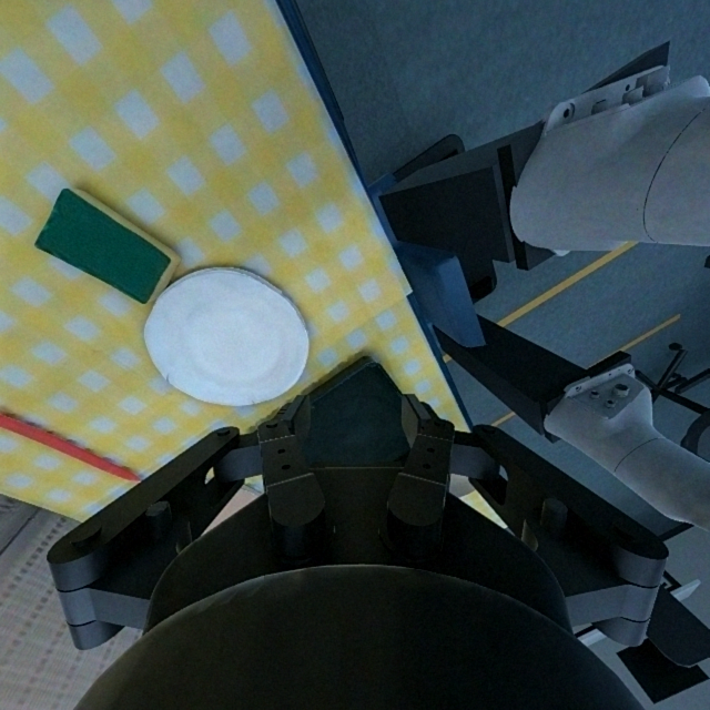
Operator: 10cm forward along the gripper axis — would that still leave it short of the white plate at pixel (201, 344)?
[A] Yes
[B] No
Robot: A
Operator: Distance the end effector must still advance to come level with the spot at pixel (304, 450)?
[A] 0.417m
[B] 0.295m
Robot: B
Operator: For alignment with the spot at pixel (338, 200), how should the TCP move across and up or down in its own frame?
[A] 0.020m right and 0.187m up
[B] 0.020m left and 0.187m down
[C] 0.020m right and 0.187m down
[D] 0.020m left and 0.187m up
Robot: D
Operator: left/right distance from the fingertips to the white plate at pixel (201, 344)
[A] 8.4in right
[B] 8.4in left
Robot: B
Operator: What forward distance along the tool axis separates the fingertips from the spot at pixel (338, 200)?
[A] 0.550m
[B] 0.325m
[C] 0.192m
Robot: C
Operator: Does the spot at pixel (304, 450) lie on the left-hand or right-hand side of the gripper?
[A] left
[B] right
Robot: A
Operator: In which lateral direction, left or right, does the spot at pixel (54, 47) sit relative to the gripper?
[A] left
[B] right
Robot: A
